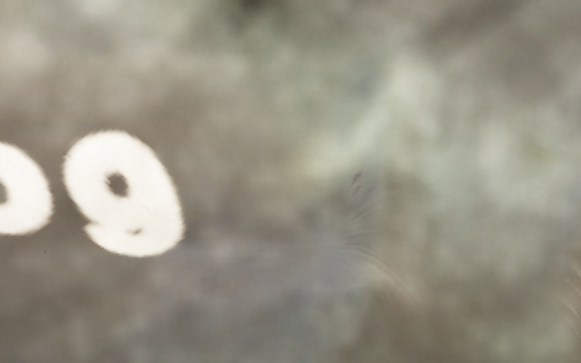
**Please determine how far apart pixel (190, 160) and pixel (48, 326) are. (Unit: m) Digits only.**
0.060

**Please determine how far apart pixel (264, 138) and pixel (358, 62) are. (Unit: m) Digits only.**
0.030

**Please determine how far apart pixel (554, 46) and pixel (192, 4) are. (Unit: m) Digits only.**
0.086

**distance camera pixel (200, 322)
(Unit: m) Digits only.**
0.470

